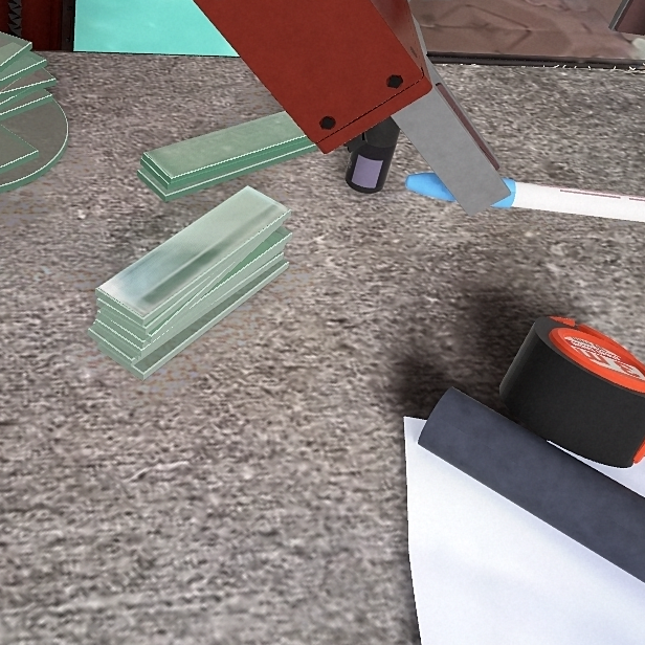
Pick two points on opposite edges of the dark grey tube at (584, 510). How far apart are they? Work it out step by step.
Physical size ≈ 3.1 cm
Edges: (569, 537), (606, 475)
Size in the image = √((606 − 569)² + (537 − 475)²) = 72 px
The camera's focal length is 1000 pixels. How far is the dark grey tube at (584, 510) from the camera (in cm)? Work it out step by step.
Distance from the camera = focal length × physical size ÷ size in the image = 1000 × 3.1 ÷ 72 = 43.1 cm
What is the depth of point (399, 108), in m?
0.325
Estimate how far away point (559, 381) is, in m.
0.431
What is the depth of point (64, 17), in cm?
113.4
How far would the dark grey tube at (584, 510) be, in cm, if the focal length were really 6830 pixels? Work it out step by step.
Distance from the camera = focal length × physical size ÷ size in the image = 6830 × 3.1 ÷ 72 = 294.1 cm
